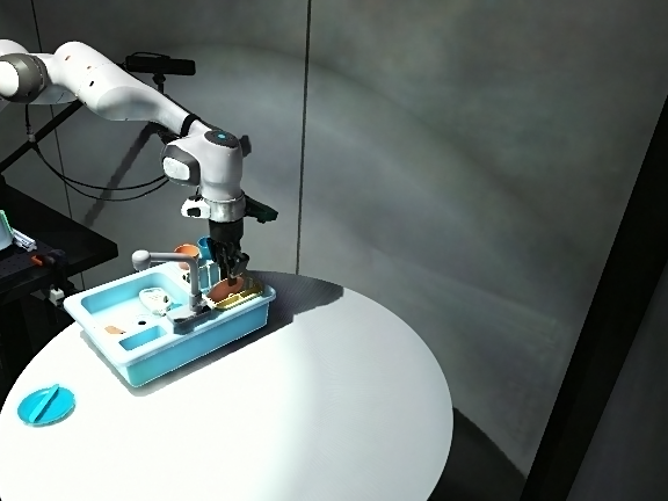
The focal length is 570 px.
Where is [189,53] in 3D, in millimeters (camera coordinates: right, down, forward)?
(-474, -650, 1933)

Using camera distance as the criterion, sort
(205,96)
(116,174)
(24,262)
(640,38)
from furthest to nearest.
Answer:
(116,174), (205,96), (24,262), (640,38)

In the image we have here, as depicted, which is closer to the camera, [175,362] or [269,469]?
[269,469]

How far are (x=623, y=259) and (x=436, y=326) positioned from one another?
2.021 feet

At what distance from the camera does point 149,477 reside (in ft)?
3.420

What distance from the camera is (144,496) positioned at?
1.008m

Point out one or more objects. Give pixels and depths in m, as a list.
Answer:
- blue toy sink (150, 336): 1.252 m
- blue plate (62, 394): 1.193 m
- toy soap bottle (155, 299): 1.382 m
- yellow dish rack (260, 290): 1.373 m
- grey toy faucet (139, 262): 1.117 m

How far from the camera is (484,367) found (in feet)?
6.012

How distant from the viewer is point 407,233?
1.775 meters

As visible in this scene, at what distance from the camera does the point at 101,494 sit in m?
1.009

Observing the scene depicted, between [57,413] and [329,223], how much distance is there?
1.014 m

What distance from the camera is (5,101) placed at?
54.96 inches

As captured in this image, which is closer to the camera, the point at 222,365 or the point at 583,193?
the point at 222,365

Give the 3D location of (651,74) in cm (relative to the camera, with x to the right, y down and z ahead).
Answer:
(72.1, -40.0, 125.4)

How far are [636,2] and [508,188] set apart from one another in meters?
0.531

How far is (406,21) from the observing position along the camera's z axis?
150.3 cm

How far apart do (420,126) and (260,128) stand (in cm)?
57.4

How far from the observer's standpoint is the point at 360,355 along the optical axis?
1.356m
